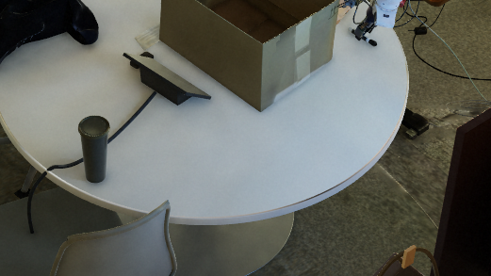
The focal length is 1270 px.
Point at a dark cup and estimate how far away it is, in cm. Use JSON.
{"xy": [94, 141], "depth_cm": 366.8}
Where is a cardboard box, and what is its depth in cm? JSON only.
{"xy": [271, 42], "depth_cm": 394.8}
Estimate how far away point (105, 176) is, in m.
3.80
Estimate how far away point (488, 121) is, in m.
2.56
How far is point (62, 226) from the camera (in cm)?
399.3
